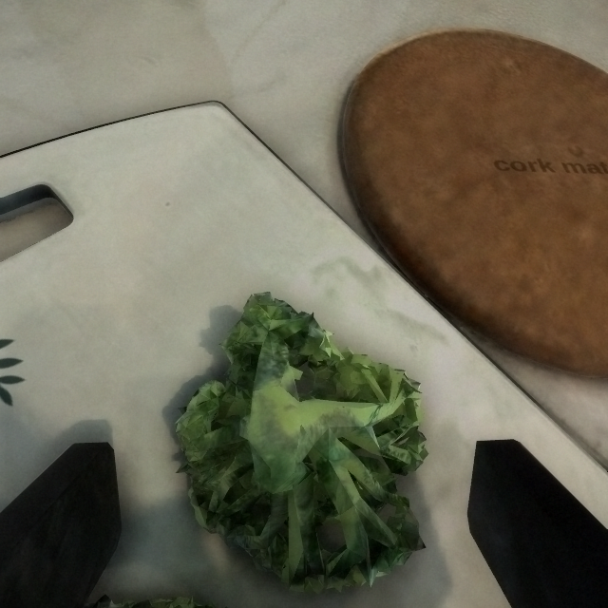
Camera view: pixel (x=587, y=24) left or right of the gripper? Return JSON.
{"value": "right"}

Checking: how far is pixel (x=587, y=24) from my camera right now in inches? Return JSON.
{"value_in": 9.5}

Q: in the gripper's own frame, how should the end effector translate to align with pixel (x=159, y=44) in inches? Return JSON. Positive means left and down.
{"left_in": 2.4, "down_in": -5.0}

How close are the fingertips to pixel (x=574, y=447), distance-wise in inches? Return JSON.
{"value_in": 3.4}

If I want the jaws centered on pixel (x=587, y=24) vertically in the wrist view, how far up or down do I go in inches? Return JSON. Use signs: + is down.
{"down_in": -6.9}

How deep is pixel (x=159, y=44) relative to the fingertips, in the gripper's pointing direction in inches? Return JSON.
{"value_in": 4.4}

